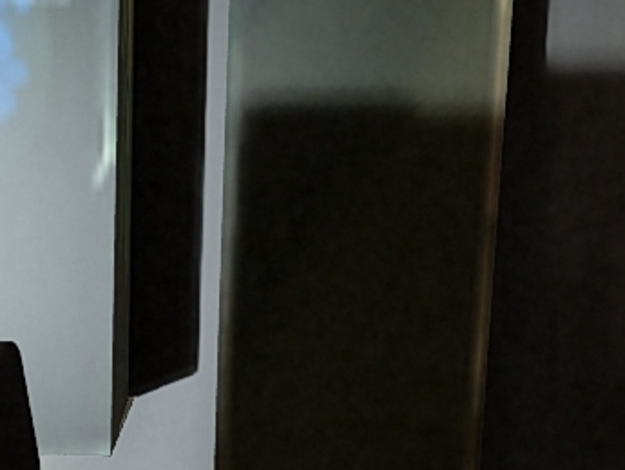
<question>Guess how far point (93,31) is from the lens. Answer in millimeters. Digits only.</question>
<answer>178</answer>
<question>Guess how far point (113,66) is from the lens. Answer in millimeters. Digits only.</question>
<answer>179</answer>
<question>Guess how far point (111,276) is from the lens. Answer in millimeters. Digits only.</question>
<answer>182</answer>
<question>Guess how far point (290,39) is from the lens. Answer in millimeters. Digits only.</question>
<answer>171</answer>
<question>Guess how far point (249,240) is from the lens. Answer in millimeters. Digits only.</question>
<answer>174</answer>
